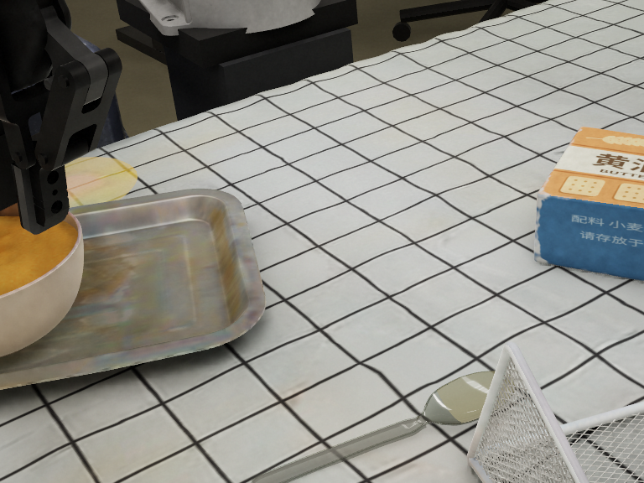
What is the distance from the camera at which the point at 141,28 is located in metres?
1.02

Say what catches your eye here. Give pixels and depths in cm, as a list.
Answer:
- wire mesh basket (542, 409): 34.6 cm
- spoon (466, 397): 47.7 cm

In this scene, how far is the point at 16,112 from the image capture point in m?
0.43

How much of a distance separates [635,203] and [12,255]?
335 millimetres

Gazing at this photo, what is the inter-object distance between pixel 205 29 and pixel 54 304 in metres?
0.47

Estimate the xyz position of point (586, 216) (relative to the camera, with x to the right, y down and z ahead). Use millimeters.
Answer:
(147, -14, 547)

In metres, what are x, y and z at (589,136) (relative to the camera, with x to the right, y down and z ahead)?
(0.165, -0.065, 0.606)

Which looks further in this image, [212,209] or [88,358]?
[212,209]

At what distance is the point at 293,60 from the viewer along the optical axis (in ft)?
3.13

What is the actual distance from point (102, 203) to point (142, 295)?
0.343 ft

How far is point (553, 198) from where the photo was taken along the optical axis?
0.55m

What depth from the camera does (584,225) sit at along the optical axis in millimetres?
550

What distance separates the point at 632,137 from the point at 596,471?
25.1 cm

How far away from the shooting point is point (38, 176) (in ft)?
1.47

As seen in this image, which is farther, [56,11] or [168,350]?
[168,350]

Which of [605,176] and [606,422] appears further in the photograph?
[605,176]

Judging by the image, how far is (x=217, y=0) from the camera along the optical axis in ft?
3.02

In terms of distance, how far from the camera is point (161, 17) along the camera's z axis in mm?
965
